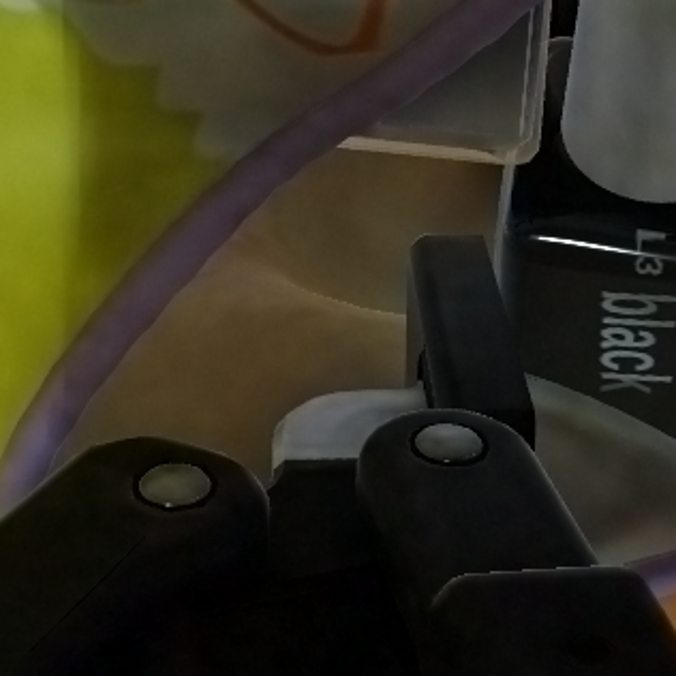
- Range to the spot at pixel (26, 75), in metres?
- about 0.142 metres
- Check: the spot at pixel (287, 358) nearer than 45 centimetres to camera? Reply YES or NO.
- YES
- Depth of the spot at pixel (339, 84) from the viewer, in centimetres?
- about 14.1 centimetres
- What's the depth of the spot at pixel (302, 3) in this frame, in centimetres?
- about 13.2 centimetres
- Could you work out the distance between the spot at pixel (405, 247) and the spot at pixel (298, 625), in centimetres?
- about 13.3 centimetres
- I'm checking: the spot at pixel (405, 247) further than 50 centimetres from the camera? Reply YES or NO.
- NO
